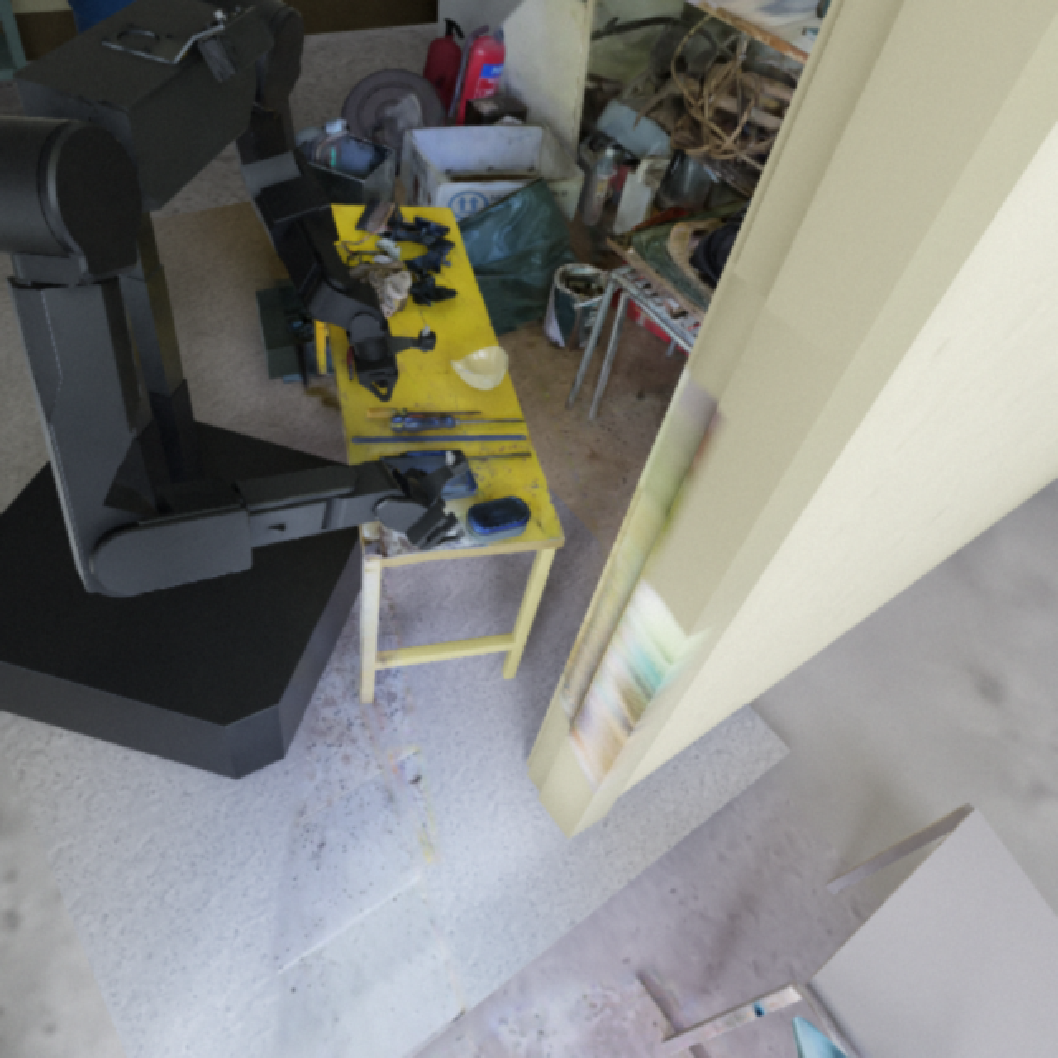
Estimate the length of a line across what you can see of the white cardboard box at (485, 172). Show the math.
Physical size ≈ 58.7 cm
Edge pixels: (400, 171), (584, 174)
Size in the image = √((584 − 400)² + (174 − 171)²) = 184 px
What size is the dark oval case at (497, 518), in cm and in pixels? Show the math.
Physical size ≈ 10.9 cm
Edge pixels: (464, 526), (530, 512)
Size in the image = √((530 − 464)² + (526 − 512)²) = 67 px
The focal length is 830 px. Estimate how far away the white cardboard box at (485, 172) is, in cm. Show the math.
Depth = focal length × physical size / size in the image = 830 × 58.7 / 184 = 264.8 cm
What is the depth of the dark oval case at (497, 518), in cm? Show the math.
Depth = focal length × physical size / size in the image = 830 × 10.9 / 67 = 135.0 cm
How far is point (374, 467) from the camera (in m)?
1.091
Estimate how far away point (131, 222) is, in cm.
78.7
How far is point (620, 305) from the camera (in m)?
2.015
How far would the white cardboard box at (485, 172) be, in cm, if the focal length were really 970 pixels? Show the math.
Depth = focal length × physical size / size in the image = 970 × 58.7 / 184 = 309.5 cm
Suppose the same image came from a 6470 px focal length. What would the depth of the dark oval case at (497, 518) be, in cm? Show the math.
Depth = focal length × physical size / size in the image = 6470 × 10.9 / 67 = 1052.6 cm
